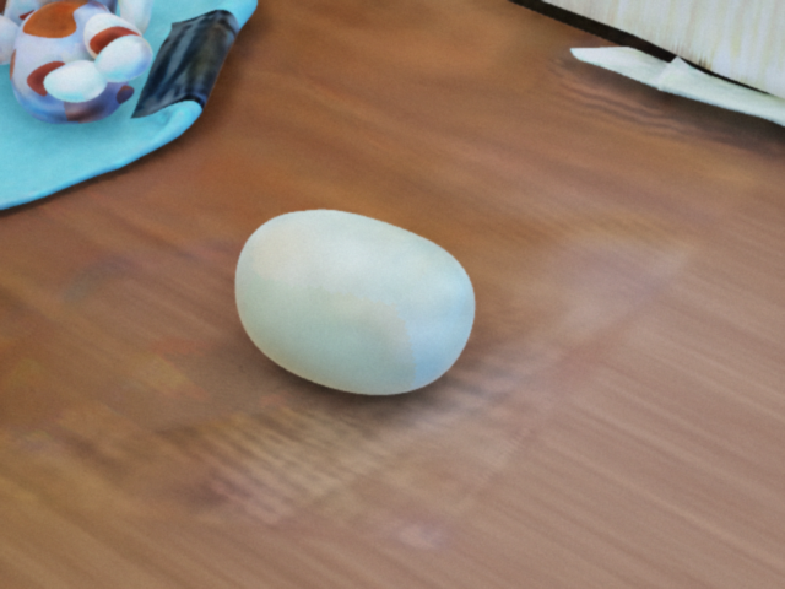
Question: the white rounded ovoid, width
Round it.
Answer: 5 cm.

Question: How far is the white rounded ovoid from me, looking through this camera? Round it.
Answer: 48 cm.

